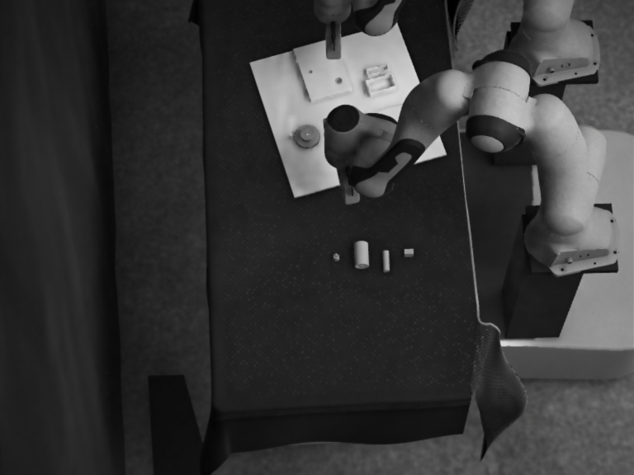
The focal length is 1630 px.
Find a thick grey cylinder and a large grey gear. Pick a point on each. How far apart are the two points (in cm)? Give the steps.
Thick grey cylinder: pixel (359, 251), depth ≈ 379.9 cm
Large grey gear: pixel (299, 134), depth ≈ 393.7 cm
Gap across the image ≈ 31.6 cm
Depth gap = 393.7 - 379.9 = 13.8 cm
Distance = √(gap across the image² + depth gap²) = √(31.6² + 13.8²) = 34.5 cm
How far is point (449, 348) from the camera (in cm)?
373.9
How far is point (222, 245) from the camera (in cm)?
384.1
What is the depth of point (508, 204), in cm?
442.2
